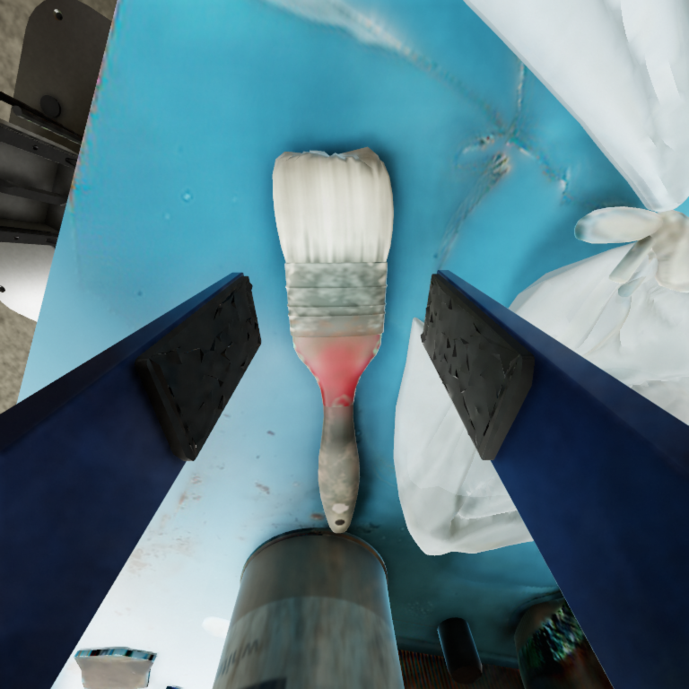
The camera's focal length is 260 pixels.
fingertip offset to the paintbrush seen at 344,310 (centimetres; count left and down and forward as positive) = (+0, +1, +2)
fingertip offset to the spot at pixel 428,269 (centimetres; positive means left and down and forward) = (-4, +0, +4)
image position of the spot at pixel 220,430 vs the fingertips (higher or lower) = lower
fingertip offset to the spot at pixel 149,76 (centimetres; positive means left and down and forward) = (+7, -7, +4)
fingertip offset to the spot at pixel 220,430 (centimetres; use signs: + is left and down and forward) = (+7, +8, +2)
